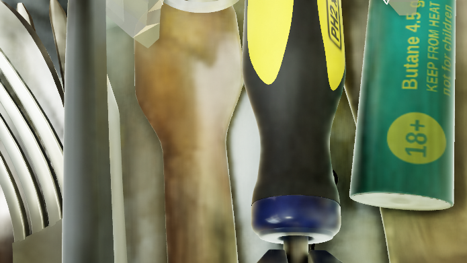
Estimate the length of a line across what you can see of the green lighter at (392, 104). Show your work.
True size ≈ 2.4 cm
Edges: (358, 104), (454, 105)
Apparent size = √((454 − 358)² + (105 − 104)²) = 96 px
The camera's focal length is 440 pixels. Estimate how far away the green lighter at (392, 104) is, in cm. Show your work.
Distance = focal length × true size / apparent size = 440 × 2.4 / 96 = 11.0 cm
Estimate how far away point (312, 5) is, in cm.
11.6
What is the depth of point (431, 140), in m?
0.109
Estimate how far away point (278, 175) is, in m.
0.104
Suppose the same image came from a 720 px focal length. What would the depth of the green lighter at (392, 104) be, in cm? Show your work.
Distance = focal length × true size / apparent size = 720 × 2.4 / 96 = 18.0 cm
